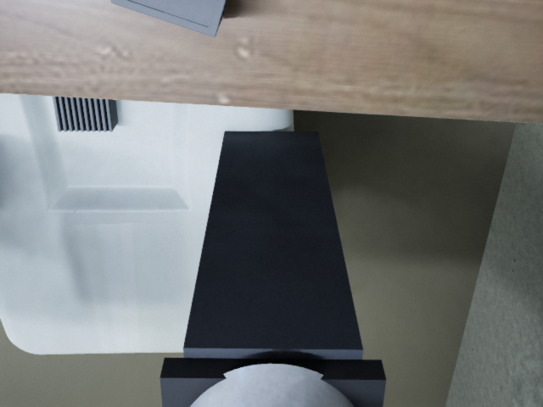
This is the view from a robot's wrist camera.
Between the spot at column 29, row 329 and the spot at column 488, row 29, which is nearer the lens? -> The spot at column 488, row 29.
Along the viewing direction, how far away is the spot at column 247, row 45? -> 15 inches.
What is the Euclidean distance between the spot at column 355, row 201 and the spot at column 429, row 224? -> 7 inches.
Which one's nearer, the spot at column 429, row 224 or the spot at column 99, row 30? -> The spot at column 99, row 30.
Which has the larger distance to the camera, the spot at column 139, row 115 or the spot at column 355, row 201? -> The spot at column 355, row 201.
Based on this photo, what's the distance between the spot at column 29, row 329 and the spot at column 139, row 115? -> 18 inches.
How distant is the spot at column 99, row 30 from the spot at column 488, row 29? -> 9 inches.
